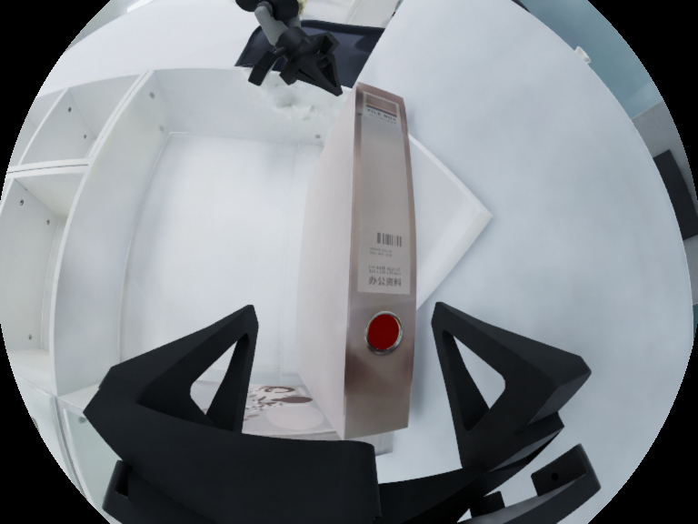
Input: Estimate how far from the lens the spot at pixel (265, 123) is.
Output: I'd say 0.571 metres.
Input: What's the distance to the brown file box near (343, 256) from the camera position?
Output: The camera is 0.184 metres from the brown file box near (343, 256).
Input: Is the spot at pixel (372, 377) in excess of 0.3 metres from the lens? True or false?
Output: false
